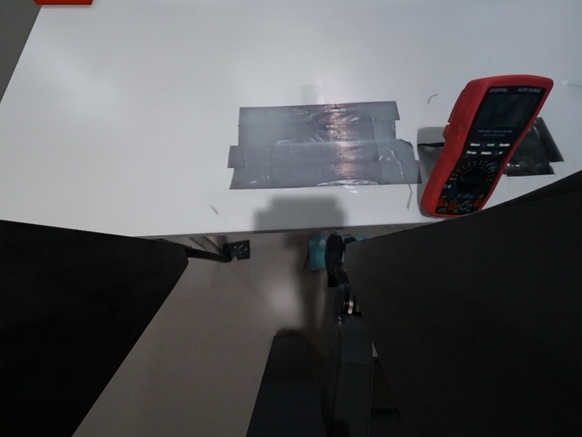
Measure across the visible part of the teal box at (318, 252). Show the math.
Physical size ≈ 16.4 cm
Edge pixels: (318, 237), (318, 270)
Apparent size = 270 − 237 = 33 px
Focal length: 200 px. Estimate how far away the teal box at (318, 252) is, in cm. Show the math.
Depth = focal length × physical size / apparent size = 200 × 16.4 / 33 = 99.4 cm
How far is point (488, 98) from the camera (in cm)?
22.6
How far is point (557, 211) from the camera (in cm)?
2.1
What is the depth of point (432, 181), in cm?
29.6
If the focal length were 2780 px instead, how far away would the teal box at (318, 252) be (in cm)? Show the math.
Depth = focal length × physical size / apparent size = 2780 × 16.4 / 33 = 1381.6 cm
